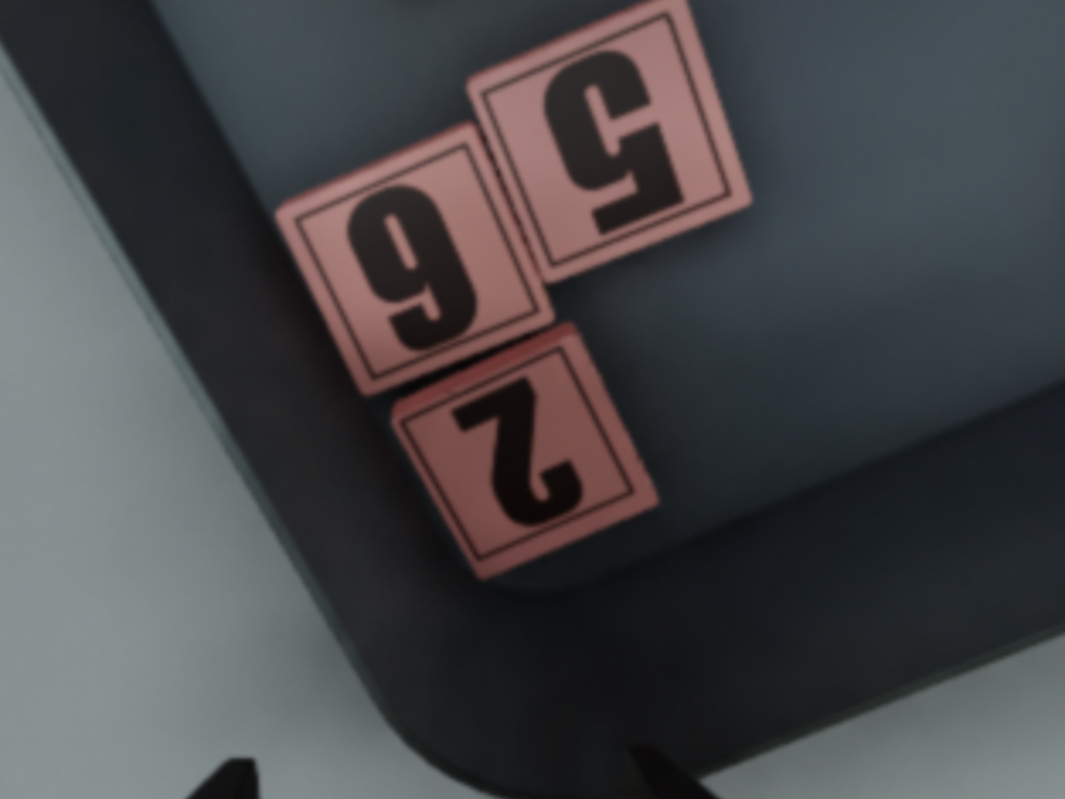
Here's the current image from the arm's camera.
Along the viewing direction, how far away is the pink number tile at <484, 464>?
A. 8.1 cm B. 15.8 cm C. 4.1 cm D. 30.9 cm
B

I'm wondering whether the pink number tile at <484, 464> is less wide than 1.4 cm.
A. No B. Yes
A

